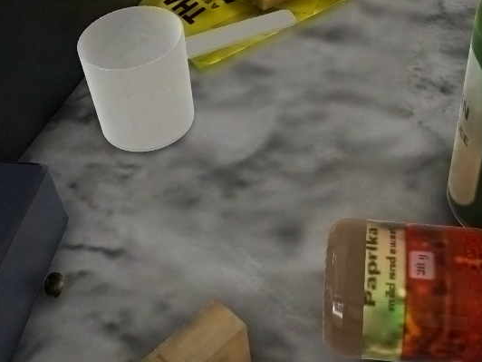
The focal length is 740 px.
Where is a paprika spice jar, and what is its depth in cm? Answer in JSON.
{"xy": [403, 302], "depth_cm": 22.2}
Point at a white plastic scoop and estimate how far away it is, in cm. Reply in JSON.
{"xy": [136, 59], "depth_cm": 35.5}
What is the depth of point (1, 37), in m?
0.313
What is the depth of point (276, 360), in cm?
25.5
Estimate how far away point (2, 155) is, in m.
0.330
